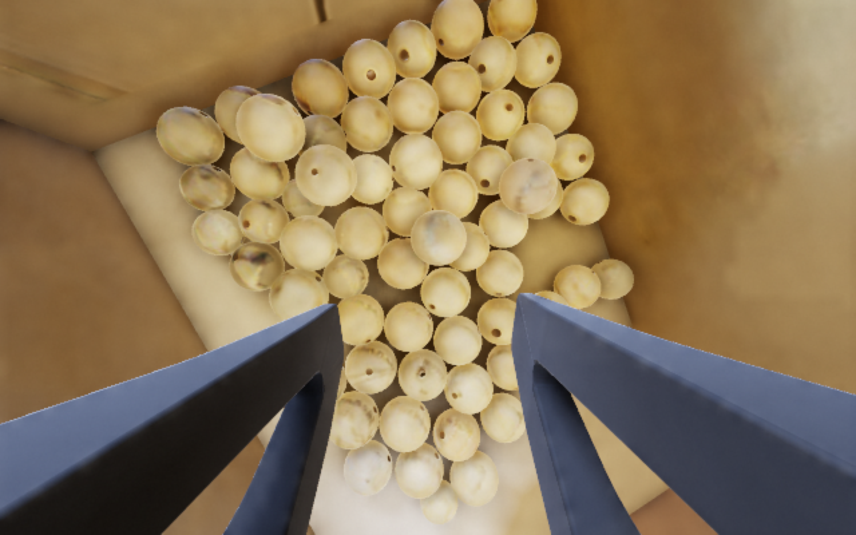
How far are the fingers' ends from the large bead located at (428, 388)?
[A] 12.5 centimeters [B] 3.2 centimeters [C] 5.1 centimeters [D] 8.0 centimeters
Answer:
[A] 12.5 centimeters
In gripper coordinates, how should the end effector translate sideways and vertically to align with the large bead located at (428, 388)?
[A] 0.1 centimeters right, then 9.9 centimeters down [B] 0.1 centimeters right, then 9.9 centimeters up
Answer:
[A] 0.1 centimeters right, then 9.9 centimeters down
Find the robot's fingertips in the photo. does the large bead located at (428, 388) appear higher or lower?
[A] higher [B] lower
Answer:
[B] lower
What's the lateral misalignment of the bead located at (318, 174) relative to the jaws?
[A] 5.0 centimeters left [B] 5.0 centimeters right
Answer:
[A] 5.0 centimeters left
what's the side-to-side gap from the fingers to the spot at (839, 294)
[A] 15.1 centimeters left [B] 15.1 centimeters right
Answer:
[B] 15.1 centimeters right
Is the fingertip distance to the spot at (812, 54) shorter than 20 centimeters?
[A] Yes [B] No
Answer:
[A] Yes
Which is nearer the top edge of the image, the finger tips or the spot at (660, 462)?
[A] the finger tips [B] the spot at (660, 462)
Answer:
[A] the finger tips
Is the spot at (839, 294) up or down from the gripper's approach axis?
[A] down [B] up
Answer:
[A] down
